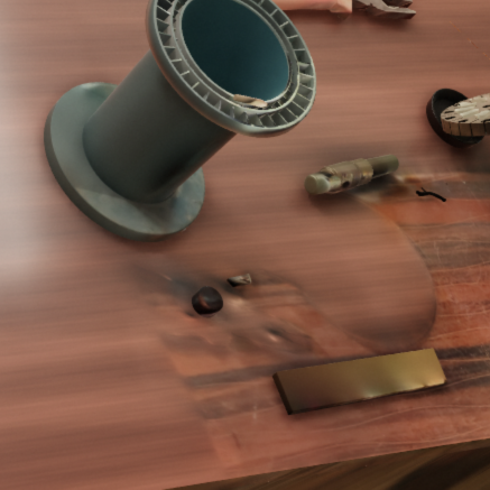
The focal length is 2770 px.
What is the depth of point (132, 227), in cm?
225.7
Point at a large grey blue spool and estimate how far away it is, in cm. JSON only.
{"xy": [100, 157], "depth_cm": 225.6}
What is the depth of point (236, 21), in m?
2.239
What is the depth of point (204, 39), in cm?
225.5
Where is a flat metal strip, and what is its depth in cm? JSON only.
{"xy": [331, 381], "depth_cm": 229.7}
